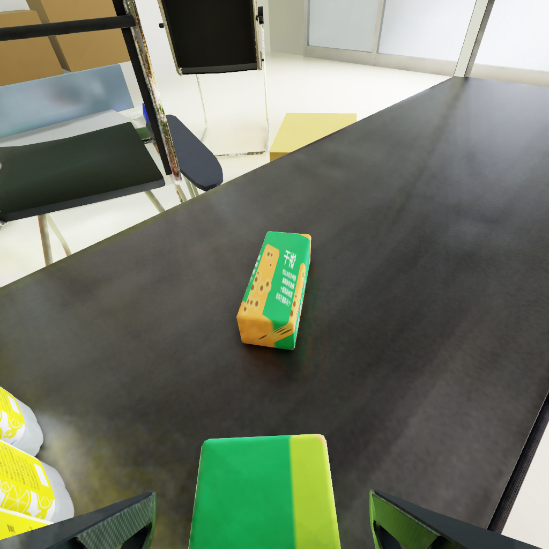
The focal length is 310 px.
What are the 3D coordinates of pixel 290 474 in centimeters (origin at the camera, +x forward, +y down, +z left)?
(12.6, 8.1, -0.6)

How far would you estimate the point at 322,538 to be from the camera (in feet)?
0.364

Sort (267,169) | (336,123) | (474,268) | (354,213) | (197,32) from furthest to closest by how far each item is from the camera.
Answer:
1. (197,32)
2. (336,123)
3. (267,169)
4. (354,213)
5. (474,268)

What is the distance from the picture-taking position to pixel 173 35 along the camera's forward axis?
1.530 metres

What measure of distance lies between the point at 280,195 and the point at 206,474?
427 mm

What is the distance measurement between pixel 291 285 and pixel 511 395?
0.202 metres

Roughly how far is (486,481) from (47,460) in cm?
31.9

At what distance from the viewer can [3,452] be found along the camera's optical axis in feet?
0.572

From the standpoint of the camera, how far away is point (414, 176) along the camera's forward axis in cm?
51.9

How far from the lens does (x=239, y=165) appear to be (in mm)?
1831

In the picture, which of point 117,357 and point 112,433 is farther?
point 117,357

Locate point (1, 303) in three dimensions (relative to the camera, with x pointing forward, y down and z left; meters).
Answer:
(0.357, 0.034, 0.314)

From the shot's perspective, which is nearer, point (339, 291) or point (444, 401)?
point (444, 401)

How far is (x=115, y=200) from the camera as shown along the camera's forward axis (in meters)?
1.617

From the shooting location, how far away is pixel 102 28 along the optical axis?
0.520 meters

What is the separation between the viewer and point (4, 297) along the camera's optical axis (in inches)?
14.34

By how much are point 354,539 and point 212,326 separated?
20.3 cm
